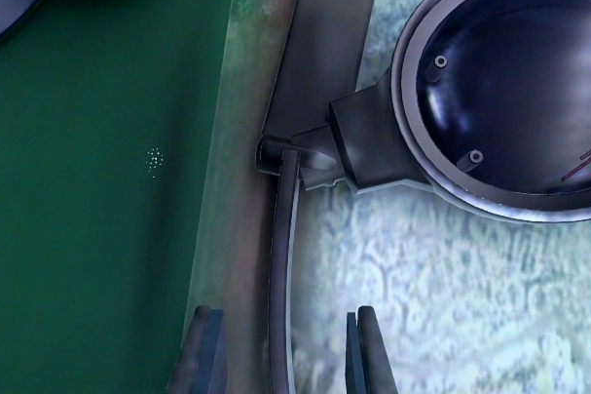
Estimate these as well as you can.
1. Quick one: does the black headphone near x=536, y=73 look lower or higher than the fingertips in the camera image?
higher
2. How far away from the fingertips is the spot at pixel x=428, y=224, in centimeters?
6.6 cm
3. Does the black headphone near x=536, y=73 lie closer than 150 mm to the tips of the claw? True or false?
true
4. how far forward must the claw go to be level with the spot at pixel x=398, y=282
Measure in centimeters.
3.7 cm
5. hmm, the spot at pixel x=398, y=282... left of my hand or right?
right
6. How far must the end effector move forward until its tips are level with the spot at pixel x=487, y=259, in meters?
0.041 m
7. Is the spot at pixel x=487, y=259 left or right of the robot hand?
right
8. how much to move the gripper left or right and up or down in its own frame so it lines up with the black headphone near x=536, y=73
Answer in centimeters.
right 8.2 cm / up 5.2 cm
